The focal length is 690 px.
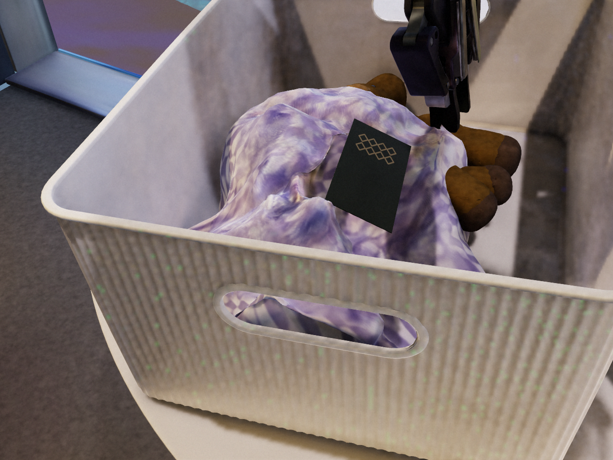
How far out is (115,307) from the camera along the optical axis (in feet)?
1.246

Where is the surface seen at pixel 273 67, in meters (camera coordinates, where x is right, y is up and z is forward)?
(-0.031, 0.151, 0.642)

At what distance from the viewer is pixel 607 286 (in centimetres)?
36.2

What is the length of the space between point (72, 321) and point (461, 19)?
1239 mm

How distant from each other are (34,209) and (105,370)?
0.602m

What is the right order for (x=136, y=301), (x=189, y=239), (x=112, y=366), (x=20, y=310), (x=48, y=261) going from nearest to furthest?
1. (x=189, y=239)
2. (x=136, y=301)
3. (x=112, y=366)
4. (x=20, y=310)
5. (x=48, y=261)

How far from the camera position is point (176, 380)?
418 mm

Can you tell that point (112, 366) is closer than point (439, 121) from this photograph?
No

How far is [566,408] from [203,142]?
1.030 feet

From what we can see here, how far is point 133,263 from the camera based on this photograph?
1.136ft

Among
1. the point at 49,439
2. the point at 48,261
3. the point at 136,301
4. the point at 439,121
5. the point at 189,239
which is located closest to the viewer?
the point at 189,239

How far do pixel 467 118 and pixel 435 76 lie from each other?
19.6 centimetres

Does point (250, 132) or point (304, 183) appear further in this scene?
point (250, 132)

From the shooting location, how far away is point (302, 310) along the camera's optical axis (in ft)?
1.163

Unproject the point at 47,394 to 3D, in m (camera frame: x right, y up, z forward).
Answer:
(-0.510, -0.324, 1.355)

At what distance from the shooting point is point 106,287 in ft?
1.207

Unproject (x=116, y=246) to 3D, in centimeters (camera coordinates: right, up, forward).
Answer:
(-9.4, -0.8, 34.1)

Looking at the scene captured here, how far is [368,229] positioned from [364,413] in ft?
0.442

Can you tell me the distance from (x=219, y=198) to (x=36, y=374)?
3.323 feet

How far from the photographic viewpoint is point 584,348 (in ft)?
0.975

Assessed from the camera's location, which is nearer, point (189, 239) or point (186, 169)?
point (189, 239)

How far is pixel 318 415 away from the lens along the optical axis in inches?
15.74

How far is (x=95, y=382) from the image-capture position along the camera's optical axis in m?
1.371
